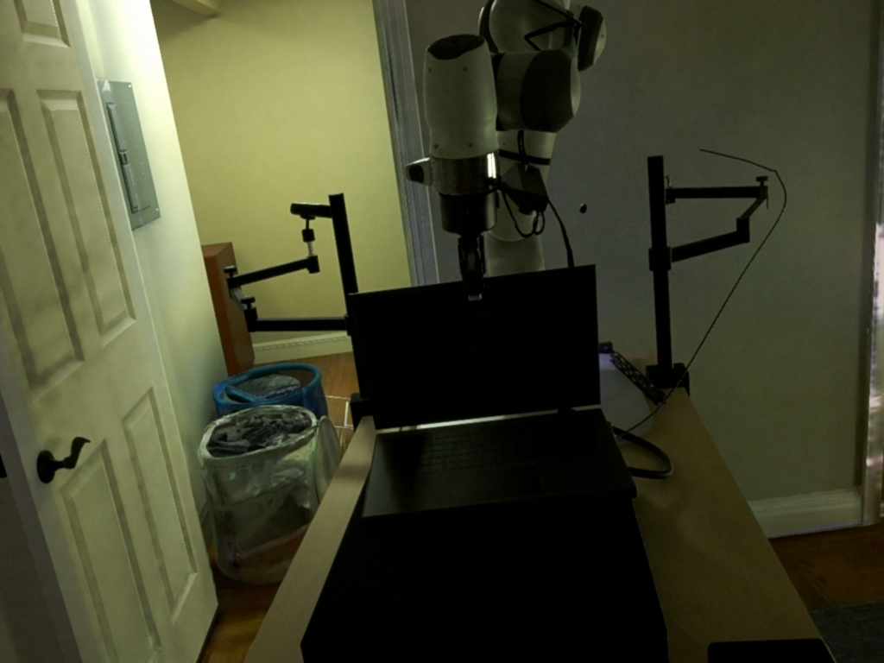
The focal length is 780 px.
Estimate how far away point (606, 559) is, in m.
0.84
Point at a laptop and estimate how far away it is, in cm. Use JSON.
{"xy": [537, 314], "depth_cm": 108.5}
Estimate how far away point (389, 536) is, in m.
0.94
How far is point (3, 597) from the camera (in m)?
1.57
